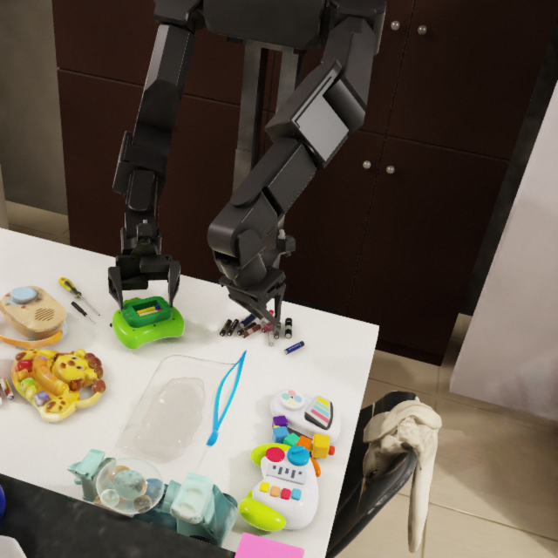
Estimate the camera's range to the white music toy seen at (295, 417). 0.951 m
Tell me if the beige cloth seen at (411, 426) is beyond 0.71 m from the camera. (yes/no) yes
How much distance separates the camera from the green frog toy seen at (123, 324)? 1.072 m
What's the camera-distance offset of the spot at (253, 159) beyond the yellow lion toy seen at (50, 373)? 0.698 m
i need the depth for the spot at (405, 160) 2.033 m
